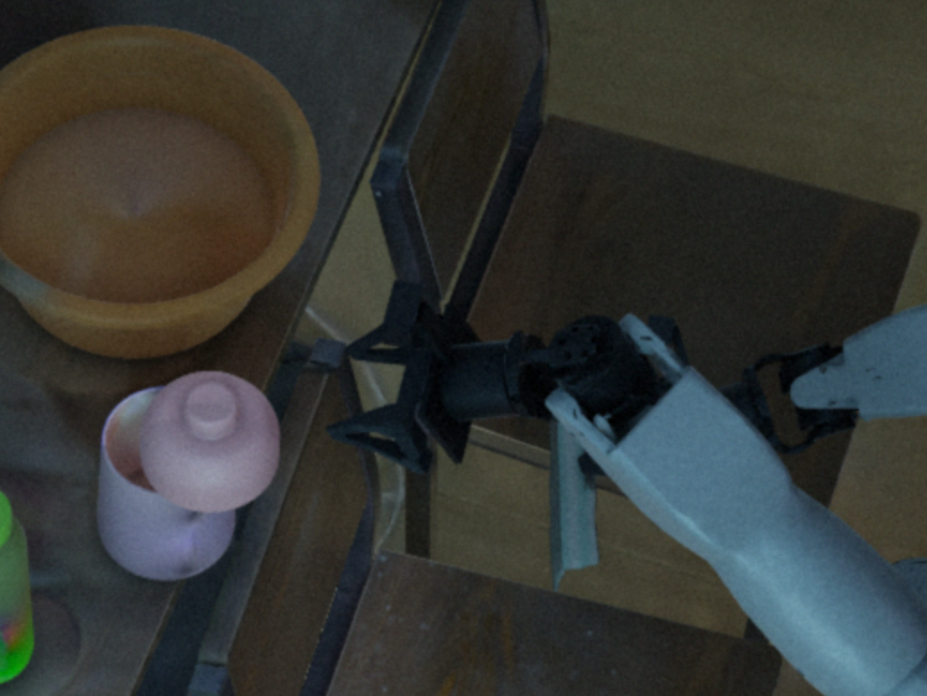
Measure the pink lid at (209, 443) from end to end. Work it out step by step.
Real span ≈ 10.9 cm
Opposite edges: (209, 371), (209, 513)
Apparent span = 513 − 371 = 142 px
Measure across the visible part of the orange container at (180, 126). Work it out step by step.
Real span ≈ 27.8 cm
Opposite edges: (148, 26), (148, 356)
Apparent span = 356 − 26 = 330 px
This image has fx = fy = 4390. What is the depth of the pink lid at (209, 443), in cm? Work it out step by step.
Distance from the camera = focal length × real span ÷ apparent span = 4390 × 10.9 ÷ 142 = 337.0 cm
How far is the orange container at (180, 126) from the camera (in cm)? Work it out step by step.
Distance from the camera = focal length × real span ÷ apparent span = 4390 × 27.8 ÷ 330 = 369.8 cm
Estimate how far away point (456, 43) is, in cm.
381.8
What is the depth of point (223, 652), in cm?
347.1
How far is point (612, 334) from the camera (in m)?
3.213
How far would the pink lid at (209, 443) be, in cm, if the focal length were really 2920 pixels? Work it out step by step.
Distance from the camera = focal length × real span ÷ apparent span = 2920 × 10.9 ÷ 142 = 224.1 cm
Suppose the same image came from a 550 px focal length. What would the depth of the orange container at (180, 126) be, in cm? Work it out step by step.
Distance from the camera = focal length × real span ÷ apparent span = 550 × 27.8 ÷ 330 = 46.3 cm
